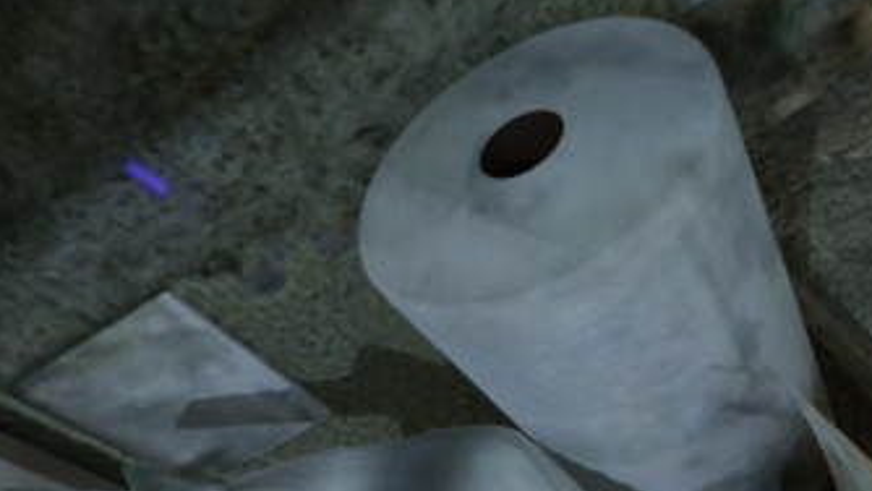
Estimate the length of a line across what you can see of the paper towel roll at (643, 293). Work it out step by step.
Physical size ≈ 14.9 cm
Opposite edges: (449, 358), (777, 249)
Apparent size = √((777 - 449)² + (358 - 249)²) = 346 px
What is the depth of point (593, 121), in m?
0.28
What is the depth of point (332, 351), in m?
0.45
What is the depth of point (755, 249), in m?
0.28
